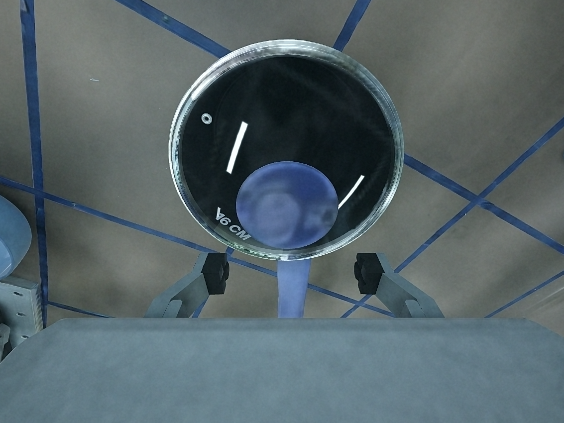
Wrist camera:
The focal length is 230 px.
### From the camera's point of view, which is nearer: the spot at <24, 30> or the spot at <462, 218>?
spot at <24, 30>

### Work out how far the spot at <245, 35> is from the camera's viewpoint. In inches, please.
8.0

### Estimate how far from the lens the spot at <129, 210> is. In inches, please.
12.0

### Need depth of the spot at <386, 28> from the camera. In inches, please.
7.8

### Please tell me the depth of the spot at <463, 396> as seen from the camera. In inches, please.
2.7

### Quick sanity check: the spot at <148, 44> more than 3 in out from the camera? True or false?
True.

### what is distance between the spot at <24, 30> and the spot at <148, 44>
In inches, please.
4.0

